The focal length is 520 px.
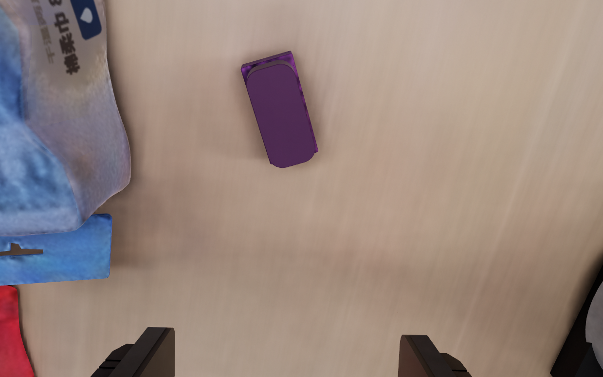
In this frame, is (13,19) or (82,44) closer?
(13,19)

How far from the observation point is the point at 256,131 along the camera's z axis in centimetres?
33.6

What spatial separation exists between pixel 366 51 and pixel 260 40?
6.5cm

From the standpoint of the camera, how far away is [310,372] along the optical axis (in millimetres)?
409

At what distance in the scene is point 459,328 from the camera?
1.322ft

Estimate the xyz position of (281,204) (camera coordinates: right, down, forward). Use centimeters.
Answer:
(-1.4, 1.1, 35.6)

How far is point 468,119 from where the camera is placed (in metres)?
0.343

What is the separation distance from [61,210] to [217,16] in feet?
0.463

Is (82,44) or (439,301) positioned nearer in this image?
(82,44)

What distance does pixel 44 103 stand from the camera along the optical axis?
0.262 m

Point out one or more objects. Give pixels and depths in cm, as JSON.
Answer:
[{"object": "purple block", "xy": [293, 133], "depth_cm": 30.5}]

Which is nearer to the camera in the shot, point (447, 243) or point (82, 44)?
point (82, 44)

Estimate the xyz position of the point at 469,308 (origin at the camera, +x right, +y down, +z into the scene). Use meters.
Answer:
(0.128, 0.091, 0.397)

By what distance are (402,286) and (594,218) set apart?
5.72 inches

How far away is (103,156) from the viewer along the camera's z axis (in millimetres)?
296

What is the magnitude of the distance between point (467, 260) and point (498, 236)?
0.091 feet

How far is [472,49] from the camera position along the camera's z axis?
326 millimetres

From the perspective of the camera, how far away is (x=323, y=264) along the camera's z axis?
37.5 centimetres
